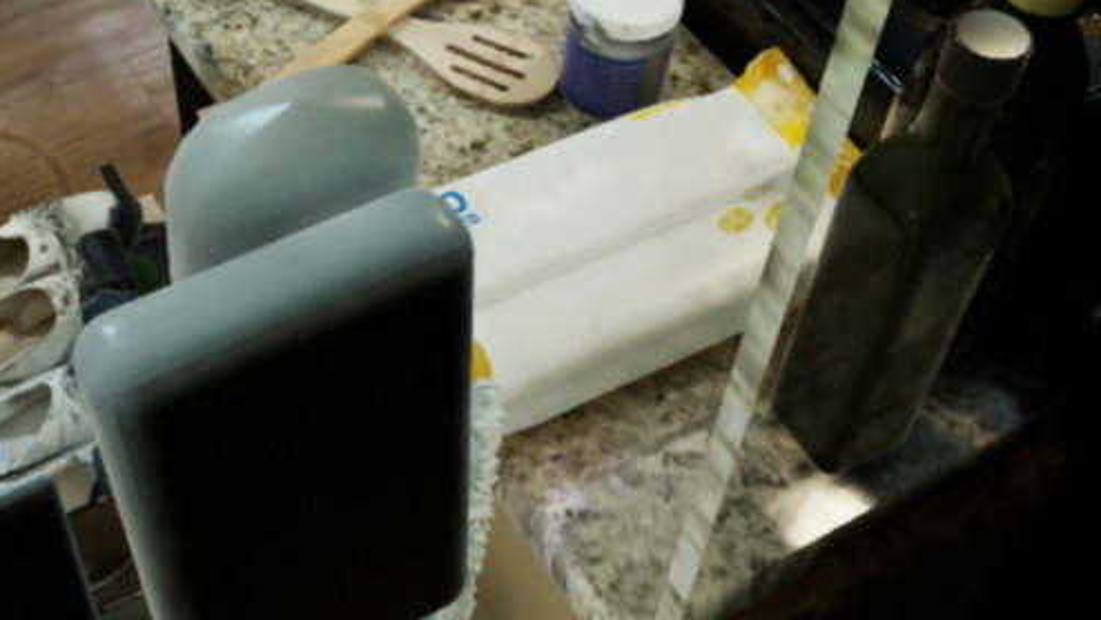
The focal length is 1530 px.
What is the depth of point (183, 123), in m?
1.65
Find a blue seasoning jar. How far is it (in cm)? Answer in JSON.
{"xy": [636, 85], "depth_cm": 91.0}
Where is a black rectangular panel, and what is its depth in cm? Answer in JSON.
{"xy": [284, 415], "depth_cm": 38.2}
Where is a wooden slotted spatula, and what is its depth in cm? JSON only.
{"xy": [431, 39], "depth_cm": 97.2}
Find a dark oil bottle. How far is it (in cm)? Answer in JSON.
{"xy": [839, 351], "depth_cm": 71.9}
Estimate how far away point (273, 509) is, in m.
0.41
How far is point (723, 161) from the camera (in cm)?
84.1
